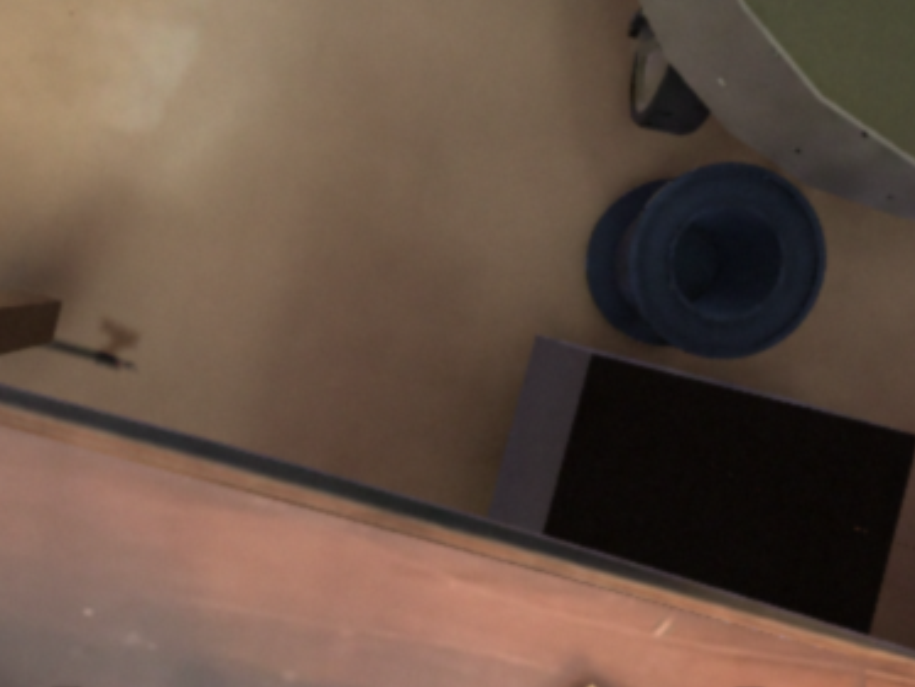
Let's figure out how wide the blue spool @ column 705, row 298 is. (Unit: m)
About 0.148 meters across.

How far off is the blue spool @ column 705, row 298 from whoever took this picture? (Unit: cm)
The camera is 100.1 centimeters from the blue spool @ column 705, row 298.

